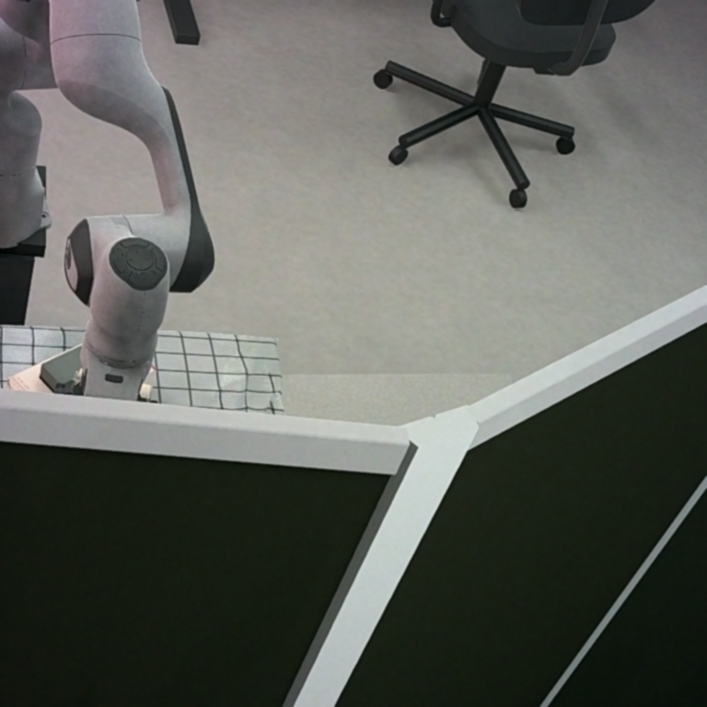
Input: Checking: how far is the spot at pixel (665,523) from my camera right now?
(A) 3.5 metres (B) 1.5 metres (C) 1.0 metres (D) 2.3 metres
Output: (B)
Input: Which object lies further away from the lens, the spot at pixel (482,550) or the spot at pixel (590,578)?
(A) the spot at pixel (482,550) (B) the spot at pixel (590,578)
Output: (B)
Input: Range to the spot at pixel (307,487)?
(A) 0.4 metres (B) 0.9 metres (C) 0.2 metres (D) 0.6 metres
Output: (B)
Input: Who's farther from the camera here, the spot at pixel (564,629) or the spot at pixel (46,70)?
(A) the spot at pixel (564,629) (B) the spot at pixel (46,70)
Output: (B)
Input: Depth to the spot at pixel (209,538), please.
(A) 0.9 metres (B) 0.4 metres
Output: (A)
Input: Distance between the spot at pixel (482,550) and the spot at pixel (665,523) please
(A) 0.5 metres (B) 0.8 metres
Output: (A)
